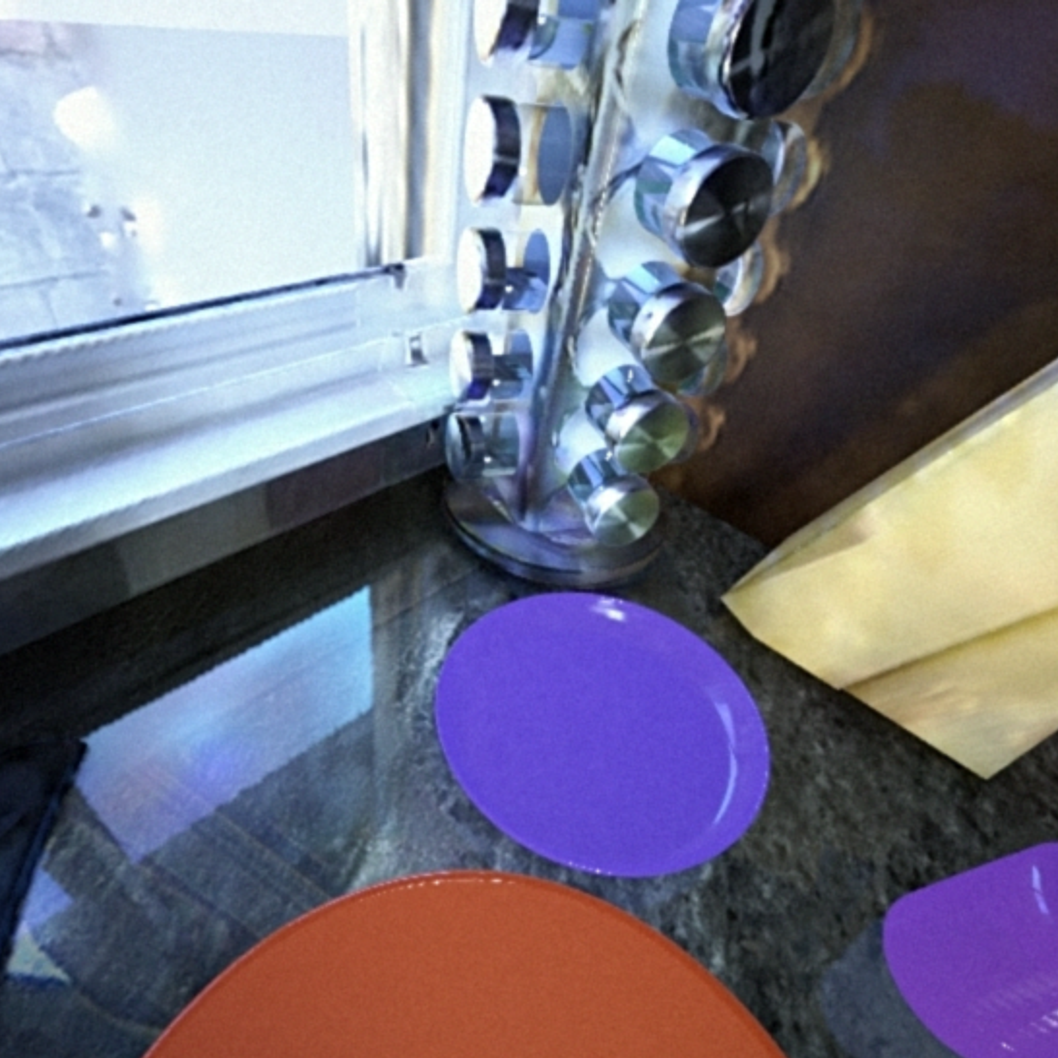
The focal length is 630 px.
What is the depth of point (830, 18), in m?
0.237
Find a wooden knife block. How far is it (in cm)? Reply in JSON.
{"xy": [890, 601], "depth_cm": 35.1}
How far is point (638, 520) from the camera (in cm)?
40.5
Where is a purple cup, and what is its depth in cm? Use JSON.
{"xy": [1045, 938], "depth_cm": 23.0}
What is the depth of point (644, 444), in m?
0.362
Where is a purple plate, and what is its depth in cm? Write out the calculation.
Position in the image: (644, 791)
Edges: (445, 657), (757, 813)
Size in the image = sqrt((757 - 445)^2 + (813 - 657)^2) = 349 px
True size ≈ 18.6 cm
Depth = focal length * true size / size in the image = 630 * 18.6 / 349 = 33.6 cm
